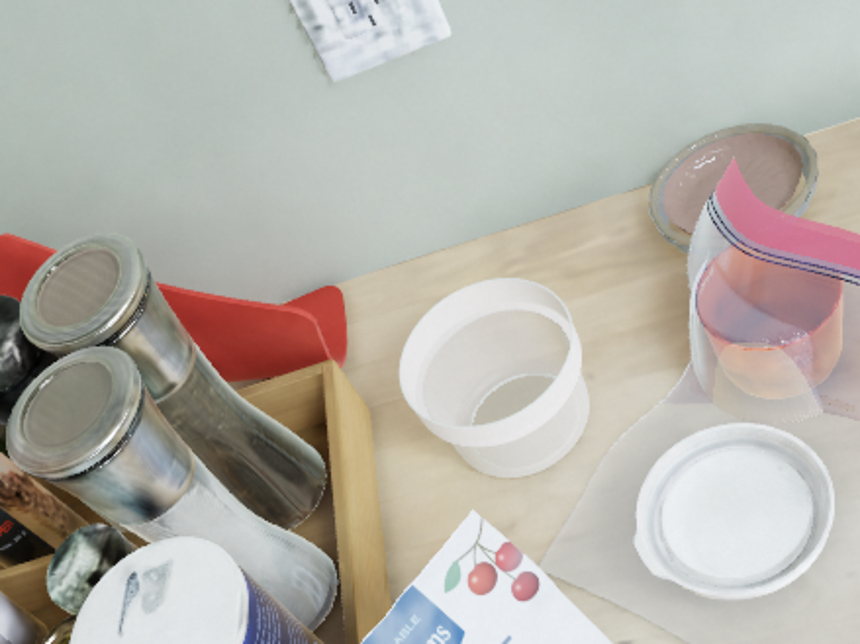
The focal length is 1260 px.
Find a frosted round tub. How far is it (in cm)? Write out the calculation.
Pixel: (504, 351)
Endpoints: (455, 291), (543, 469)
Apparent size = sqrt((543 - 455)^2 + (469 - 291)^2) = 199 px
Real size ≈ 10.6 cm
Depth = focal length * real size / apparent size = 1260 * 10.6 / 199 = 67.1 cm
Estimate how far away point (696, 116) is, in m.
0.725
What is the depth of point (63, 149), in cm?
68.5
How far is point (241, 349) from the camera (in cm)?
70.0
